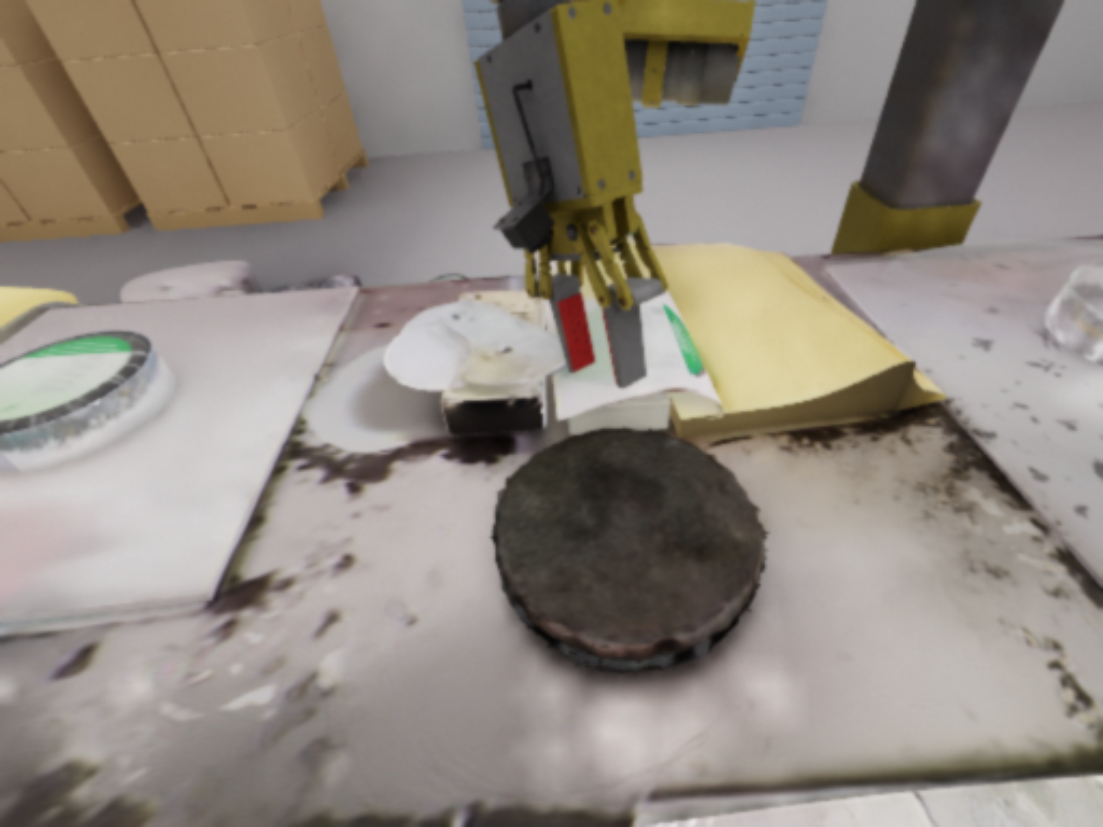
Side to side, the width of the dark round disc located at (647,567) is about 19.8 cm.
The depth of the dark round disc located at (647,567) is 36.2 cm.
